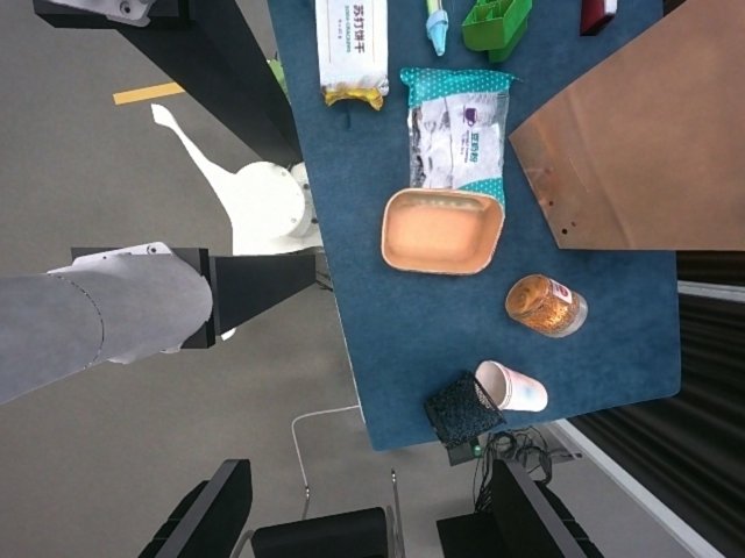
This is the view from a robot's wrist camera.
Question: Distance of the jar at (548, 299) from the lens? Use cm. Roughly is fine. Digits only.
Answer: 31

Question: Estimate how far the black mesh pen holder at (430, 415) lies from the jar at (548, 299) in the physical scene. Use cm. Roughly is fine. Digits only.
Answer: 25

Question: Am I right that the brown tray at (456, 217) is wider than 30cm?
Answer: No.

